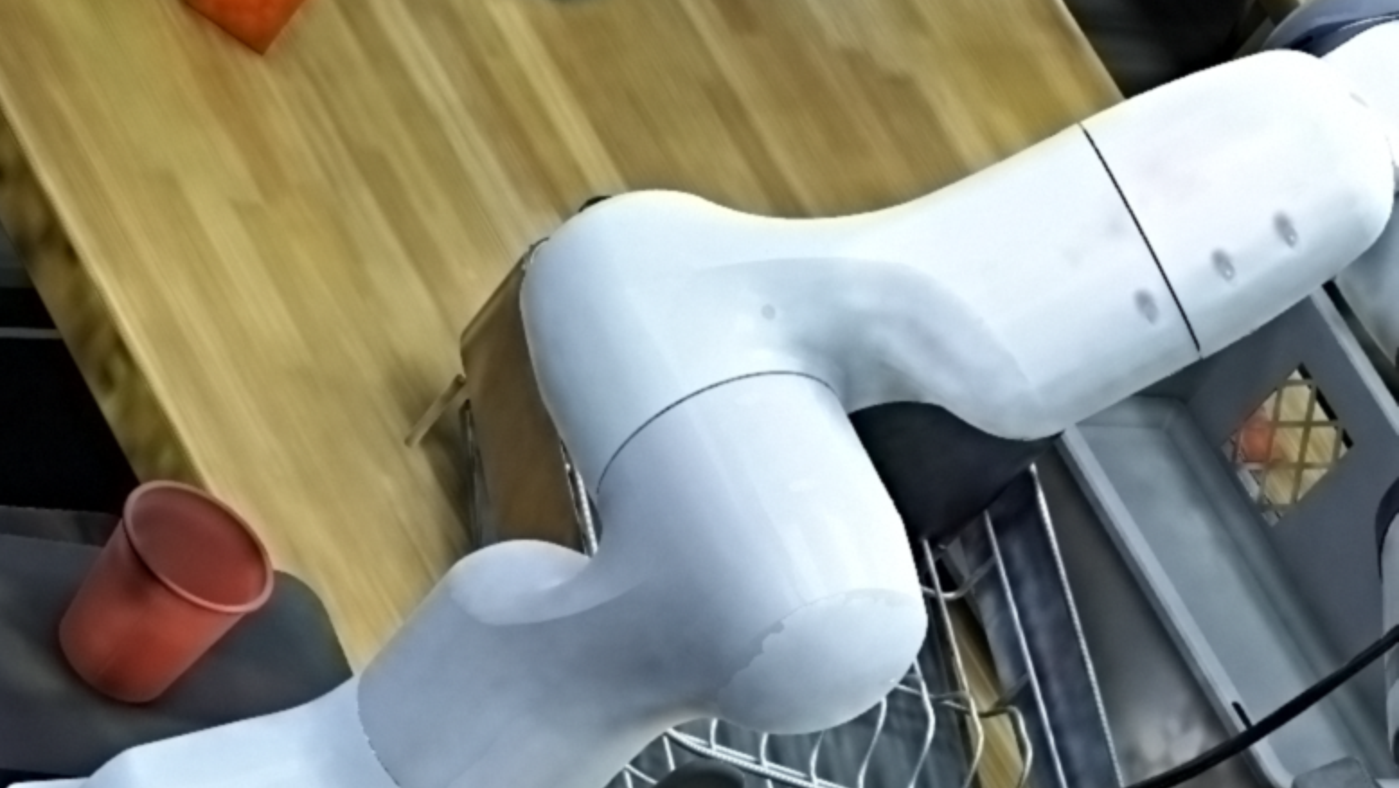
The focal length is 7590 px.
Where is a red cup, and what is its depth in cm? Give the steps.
Position in the image: (159, 583)
Edges: (75, 670), (234, 511)
Size in pixels = sqrt((234 - 75)^2 + (670 - 511)^2) = 225 px
Real size: about 10.4 cm
Distance = focal length * real size / size in pixels = 7590 * 10.4 / 225 = 350.8 cm
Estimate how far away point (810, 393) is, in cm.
311.5
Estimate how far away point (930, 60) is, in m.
4.413
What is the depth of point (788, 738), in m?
3.834
